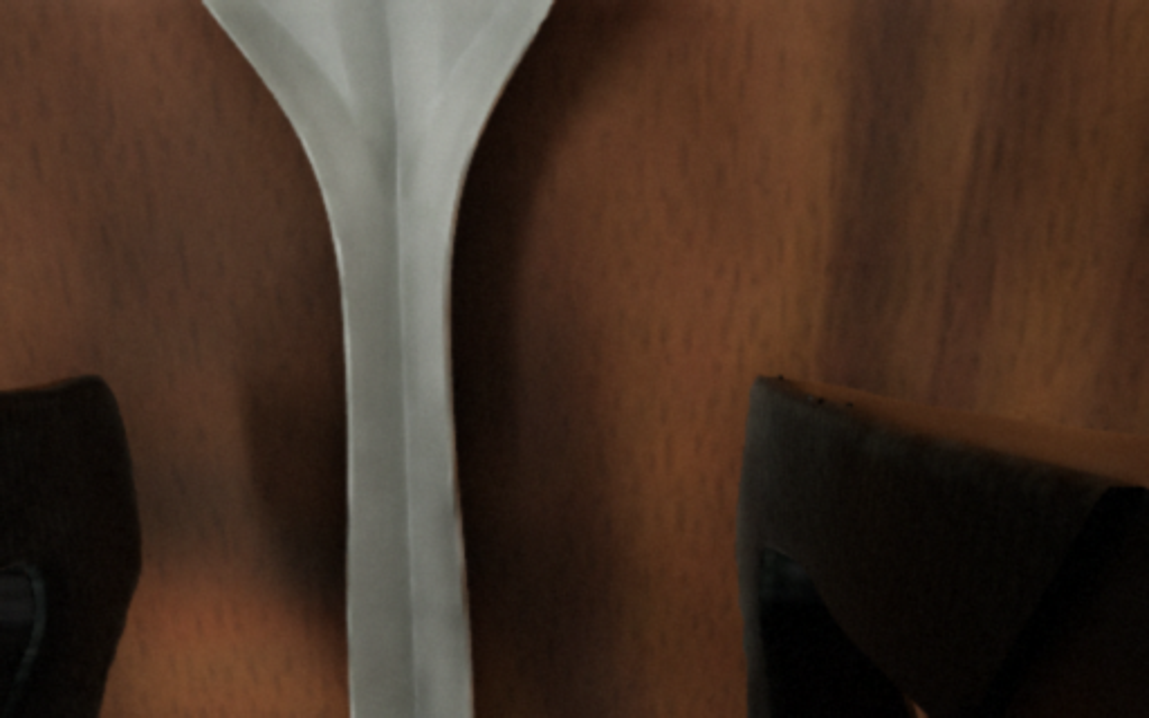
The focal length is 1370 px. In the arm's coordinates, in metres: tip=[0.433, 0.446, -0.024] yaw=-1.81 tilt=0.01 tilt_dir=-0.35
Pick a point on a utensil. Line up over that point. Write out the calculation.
Utensil: pixel (407, 66)
Where the gripper would land: (447, 407)
Offset right in the picture: about -0.002 m
Offset up in the picture: about 0.025 m
Picture right, in the arm's axes = (cos(yaw), sin(yaw)) = (cos(-1.81), sin(-1.81)) = (-0.237, -0.972)
Picture up, in the arm's axes = (-sin(yaw), cos(yaw)) = (0.972, -0.237)
Move = offset right * picture right + offset up * picture up = -0.002 * (-0.237, -0.972) + 0.025 * (0.972, -0.237) = (0.025, -0.004) m
New position = tip + move = (0.433, 0.446) + (0.025, -0.004) = (0.458, 0.442) m
Length of the move = sqrt(0.025^2 + (-0.004)^2) = 0.025 m
Lined up to begin with (within 0.02 m)? 0.025 >= 0.02, so no
